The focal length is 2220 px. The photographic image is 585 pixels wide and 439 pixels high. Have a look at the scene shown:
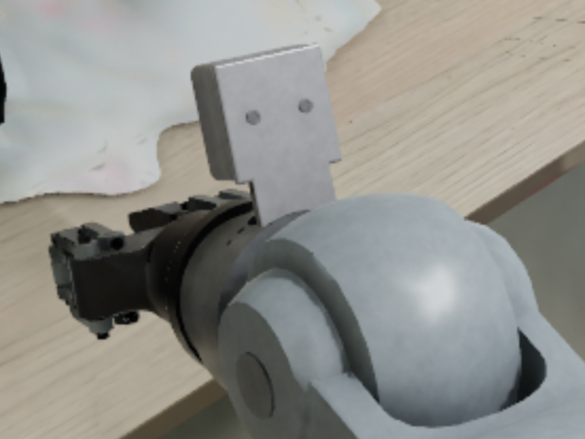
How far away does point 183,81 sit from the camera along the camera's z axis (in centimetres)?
130.1

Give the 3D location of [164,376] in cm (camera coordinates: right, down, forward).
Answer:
(-6.7, 8.2, 116.0)

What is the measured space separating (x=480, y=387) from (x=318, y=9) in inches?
26.84

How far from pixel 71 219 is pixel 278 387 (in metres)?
0.548

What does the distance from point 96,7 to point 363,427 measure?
0.709 m

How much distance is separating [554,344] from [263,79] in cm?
14.1

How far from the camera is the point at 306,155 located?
0.774 metres

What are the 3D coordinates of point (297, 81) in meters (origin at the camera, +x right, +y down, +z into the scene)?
(0.002, -0.048, 0.772)

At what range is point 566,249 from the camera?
6.510ft

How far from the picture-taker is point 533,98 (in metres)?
1.329

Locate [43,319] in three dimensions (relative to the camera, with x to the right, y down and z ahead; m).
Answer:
(-0.132, 0.053, 1.180)

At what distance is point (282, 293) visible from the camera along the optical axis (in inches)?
27.54

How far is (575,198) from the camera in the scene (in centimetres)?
194.1

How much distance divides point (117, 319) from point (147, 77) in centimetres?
42.3

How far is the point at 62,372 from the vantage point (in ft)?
3.794

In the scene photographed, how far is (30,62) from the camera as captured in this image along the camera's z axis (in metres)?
1.304

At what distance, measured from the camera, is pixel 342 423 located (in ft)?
2.222
